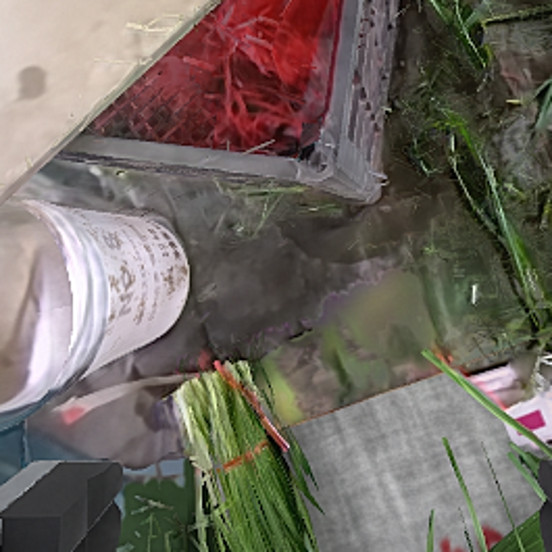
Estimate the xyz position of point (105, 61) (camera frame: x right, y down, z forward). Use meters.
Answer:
(-0.120, -0.160, 0.300)

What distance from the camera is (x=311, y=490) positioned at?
56.4 centimetres

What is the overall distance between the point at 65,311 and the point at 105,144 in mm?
375

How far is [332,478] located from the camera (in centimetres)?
55.3

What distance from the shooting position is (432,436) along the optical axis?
50.4 cm

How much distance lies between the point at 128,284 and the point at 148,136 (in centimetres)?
23.3

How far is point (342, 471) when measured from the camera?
0.547 meters

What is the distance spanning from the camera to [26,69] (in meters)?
0.325

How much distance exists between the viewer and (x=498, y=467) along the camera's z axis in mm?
481

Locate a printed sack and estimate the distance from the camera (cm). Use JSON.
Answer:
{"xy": [428, 486], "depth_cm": 51.3}

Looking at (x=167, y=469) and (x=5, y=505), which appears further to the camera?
(x=167, y=469)

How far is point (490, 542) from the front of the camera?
49.5 centimetres

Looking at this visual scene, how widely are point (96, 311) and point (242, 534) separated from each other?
0.295m

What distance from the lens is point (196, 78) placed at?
0.547 meters

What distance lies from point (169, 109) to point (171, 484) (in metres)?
0.491

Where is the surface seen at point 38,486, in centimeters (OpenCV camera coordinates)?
(-3.6, 3.1, 8.3)
